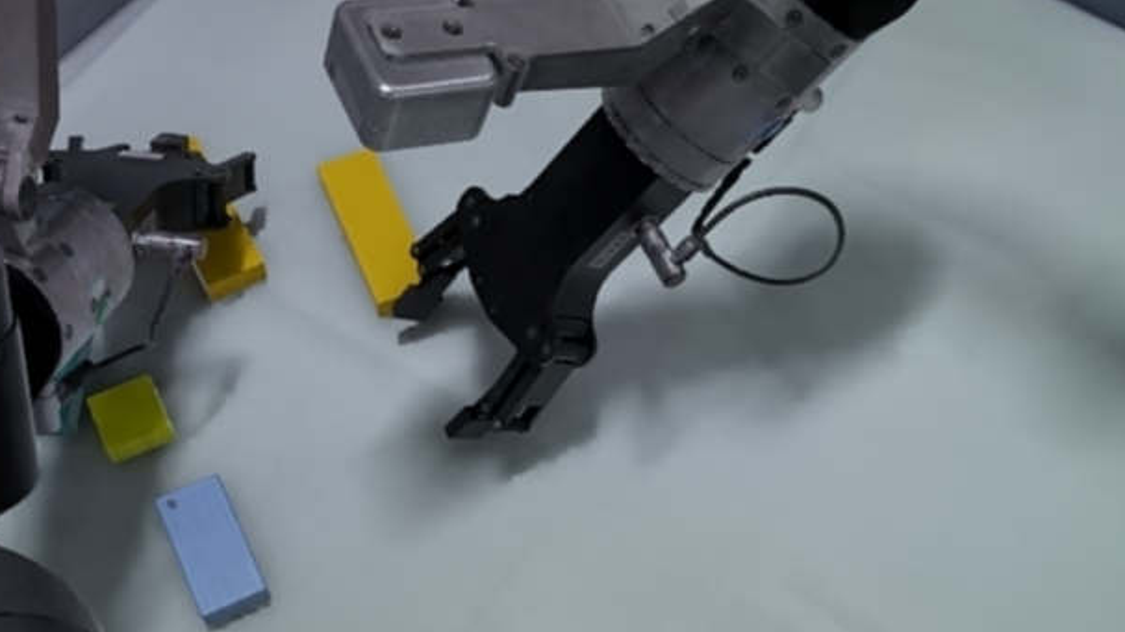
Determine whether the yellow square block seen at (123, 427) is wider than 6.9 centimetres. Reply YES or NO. NO.
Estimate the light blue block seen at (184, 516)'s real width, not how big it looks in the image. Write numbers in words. Three centimetres.
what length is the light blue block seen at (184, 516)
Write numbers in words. Six centimetres.
